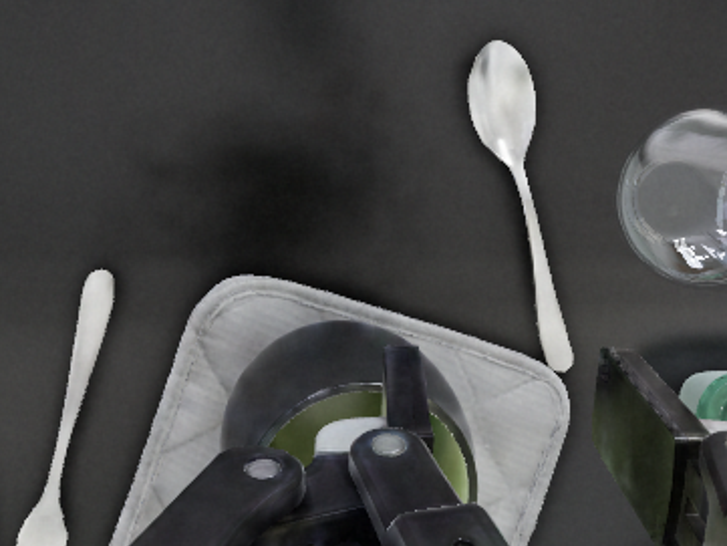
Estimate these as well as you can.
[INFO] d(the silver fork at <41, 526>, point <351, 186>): 8.9 inches
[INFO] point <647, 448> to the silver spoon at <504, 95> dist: 11.3 inches
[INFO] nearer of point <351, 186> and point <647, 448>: point <647, 448>
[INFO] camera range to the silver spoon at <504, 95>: 15.7 inches
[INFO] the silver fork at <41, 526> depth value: 15.6 inches
